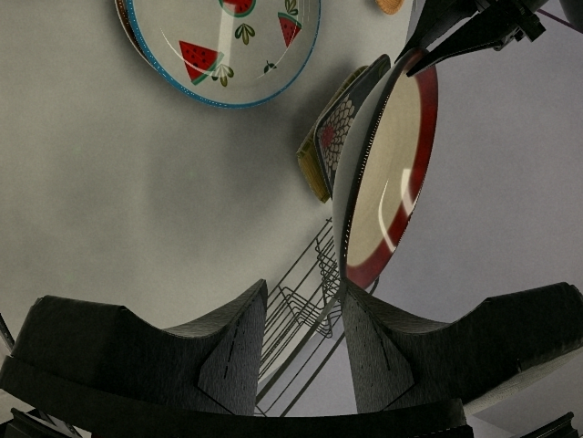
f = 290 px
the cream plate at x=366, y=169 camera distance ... 226 millimeters
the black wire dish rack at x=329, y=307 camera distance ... 404 millimeters
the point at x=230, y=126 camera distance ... 276 millimeters
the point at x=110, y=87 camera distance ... 166 millimeters
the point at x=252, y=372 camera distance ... 103 millimeters
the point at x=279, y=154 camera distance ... 358 millimeters
